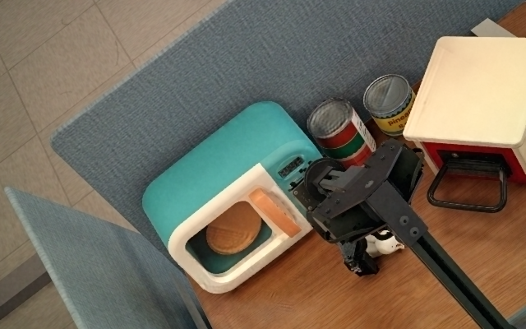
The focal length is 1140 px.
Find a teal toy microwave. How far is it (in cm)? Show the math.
Location: (254, 158)
Edge pixels: (170, 253), (312, 142)
Span in the image = sqrt((312 - 170)^2 + (253 - 142)^2) = 180 px
Real span ≈ 21.6 cm
Distance = focal length * real span / span in the image = 1140 * 21.6 / 180 = 136.8 cm
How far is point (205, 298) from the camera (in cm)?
148.5
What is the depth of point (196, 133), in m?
1.443
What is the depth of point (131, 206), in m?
1.470
